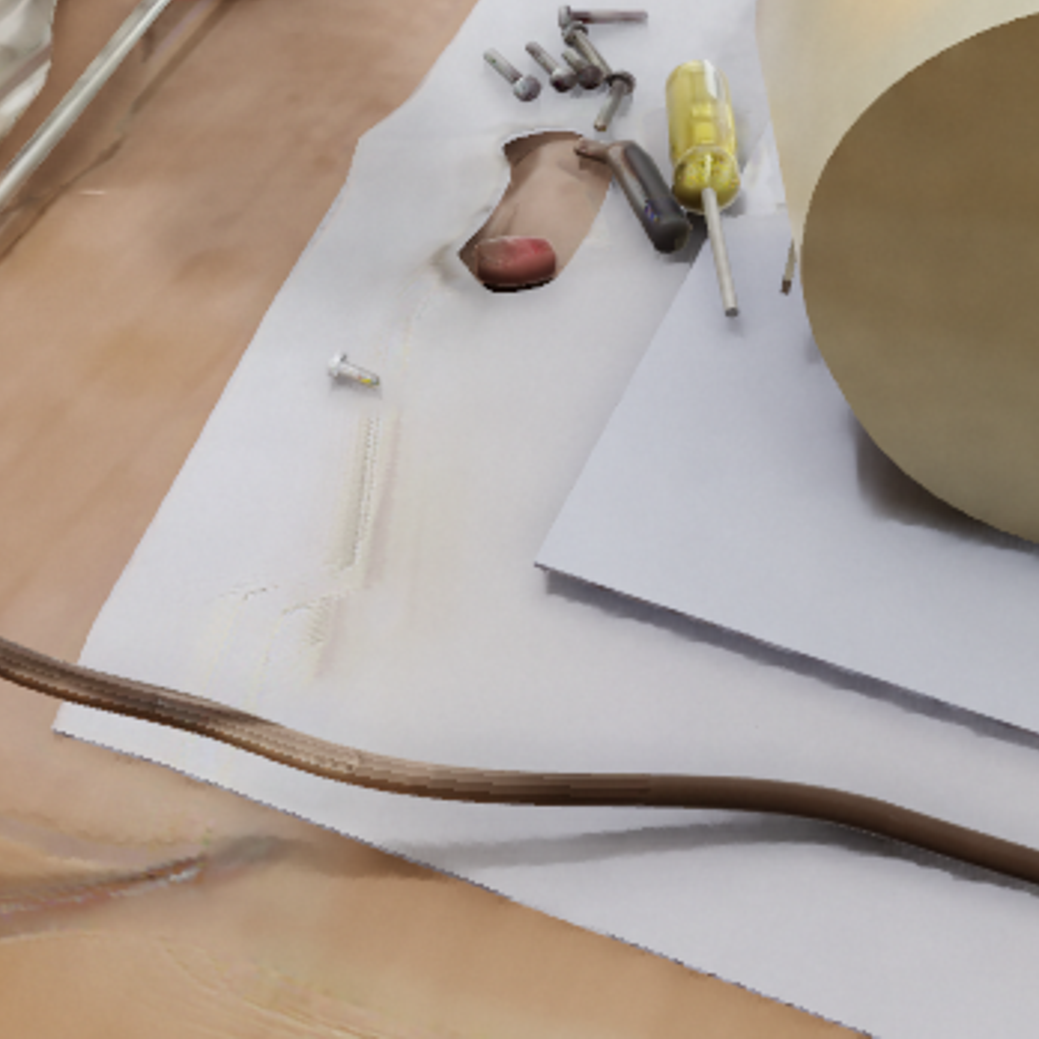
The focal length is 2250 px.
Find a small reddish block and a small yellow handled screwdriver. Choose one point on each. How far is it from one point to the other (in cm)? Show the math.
Small reddish block: pixel (529, 267), depth: about 50.0 cm
Small yellow handled screwdriver: pixel (691, 138), depth: about 51.5 cm
Gap across the image: about 4.8 cm
Depth gap = 51.5 - 50.0 = 1.5 cm
Total distance = sqrt(gap across the image^2 + depth gap^2) = sqrt(4.8^2 + 1.5^2) = 5.0 cm
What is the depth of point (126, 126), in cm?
55.0
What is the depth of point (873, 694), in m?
0.418
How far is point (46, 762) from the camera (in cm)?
40.8
